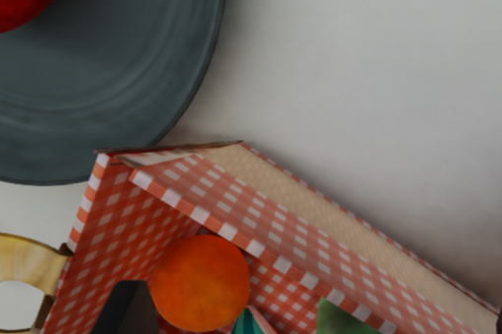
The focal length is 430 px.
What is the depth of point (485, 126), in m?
0.214
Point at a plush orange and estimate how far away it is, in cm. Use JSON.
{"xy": [193, 265], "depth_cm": 23.0}
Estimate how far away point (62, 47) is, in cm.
23.2
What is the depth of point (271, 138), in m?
0.238
